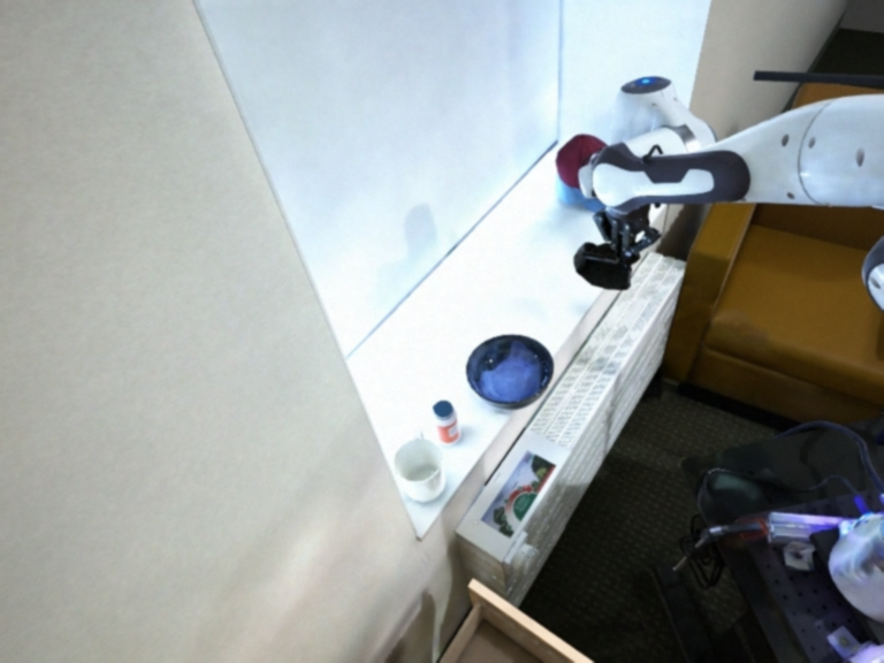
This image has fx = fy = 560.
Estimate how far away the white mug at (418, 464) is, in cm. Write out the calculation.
Actual size ≈ 11.7 cm
Edge pixels: (400, 445), (442, 490)
Size in the image = √((442 - 400)² + (490 - 445)²) = 62 px
Depth = focal length · actual size / size in the image = 560 · 11.7 / 62 = 105.7 cm
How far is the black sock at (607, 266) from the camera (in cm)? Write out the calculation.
Actual size ≈ 12.2 cm
Edge pixels: (574, 255), (630, 274)
Size in the image = √((630 - 574)² + (274 - 255)²) = 59 px
Depth = focal length · actual size / size in the image = 560 · 12.2 / 59 = 115.8 cm
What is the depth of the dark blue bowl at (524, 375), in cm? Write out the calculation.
Actual size ≈ 18.4 cm
Edge pixels: (466, 372), (553, 372)
Size in the image = 553 - 466 = 87 px
Depth = focal length · actual size / size in the image = 560 · 18.4 / 87 = 118.4 cm
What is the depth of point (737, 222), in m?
1.615
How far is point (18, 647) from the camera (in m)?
0.452
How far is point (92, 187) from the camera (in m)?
0.369
